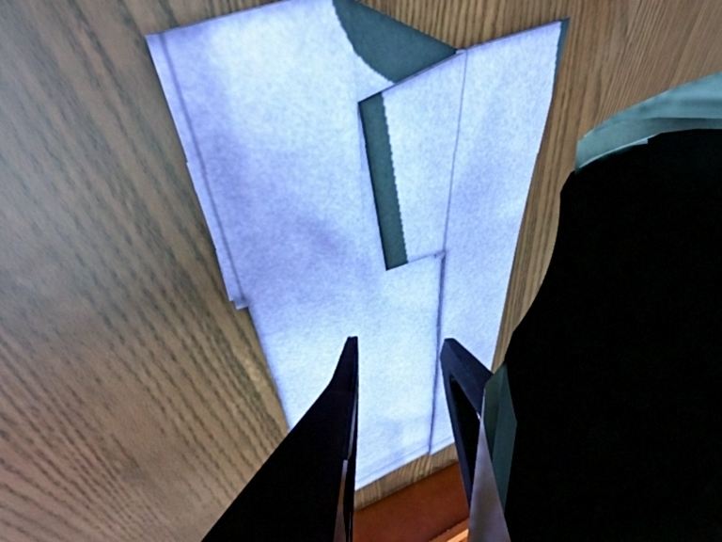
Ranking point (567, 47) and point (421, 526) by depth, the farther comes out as point (421, 526).
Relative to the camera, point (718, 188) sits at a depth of 1.2 centimeters.
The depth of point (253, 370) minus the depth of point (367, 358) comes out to -3.3 centimeters.
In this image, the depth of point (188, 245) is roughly 14.4 centimeters.
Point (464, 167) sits 18.0 centimeters from the camera.
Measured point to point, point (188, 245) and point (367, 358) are 15.6 centimeters apart.
